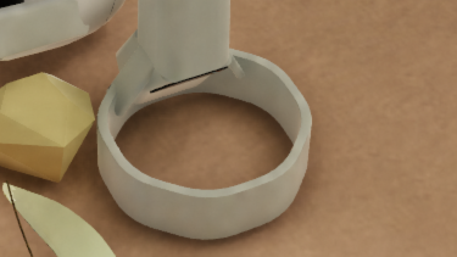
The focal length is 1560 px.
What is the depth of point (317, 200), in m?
0.670
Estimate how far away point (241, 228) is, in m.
0.648
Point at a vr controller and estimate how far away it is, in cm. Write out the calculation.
Position in the image: (201, 52)
Edges: (121, 46), (297, 88)
Size in the image = √((297 − 121)² + (88 − 46)²) = 181 px
True size ≈ 7.8 cm
Distance = focal length × true size / size in the image = 1560 × 7.8 / 181 = 67.2 cm
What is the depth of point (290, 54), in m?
0.736
